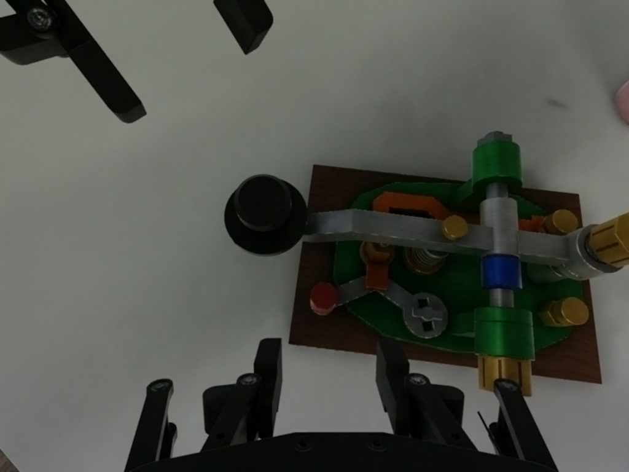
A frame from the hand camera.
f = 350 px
[INFO] the blue collar at x=494, y=273 to point x=508, y=39 dist: 255 mm
[INFO] point x=76, y=34 vs the lever at x=487, y=244 farther: the lever at x=487, y=244
[INFO] farther from viewpoint the knob at x=263, y=202 vs point x=508, y=39: point x=508, y=39
[INFO] the blue collar at x=494, y=273/point x=60, y=27 farther from lens: the blue collar at x=494, y=273
